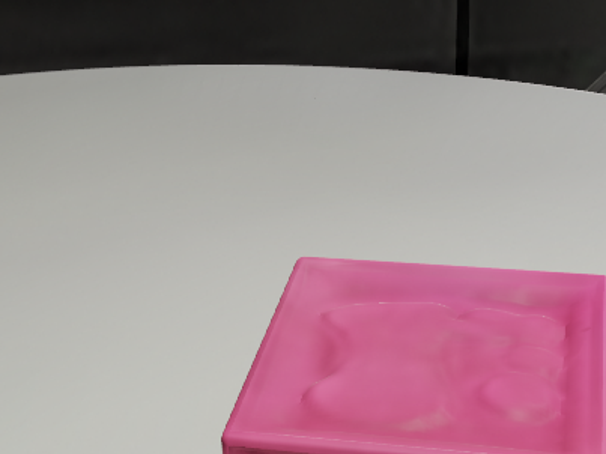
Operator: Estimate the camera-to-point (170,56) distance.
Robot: around 140.2 cm
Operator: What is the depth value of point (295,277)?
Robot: around 23.0 cm
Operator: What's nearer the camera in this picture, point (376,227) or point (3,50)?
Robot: point (376,227)
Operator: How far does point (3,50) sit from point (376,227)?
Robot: around 65.4 cm
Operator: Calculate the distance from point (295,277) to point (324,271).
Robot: around 0.6 cm
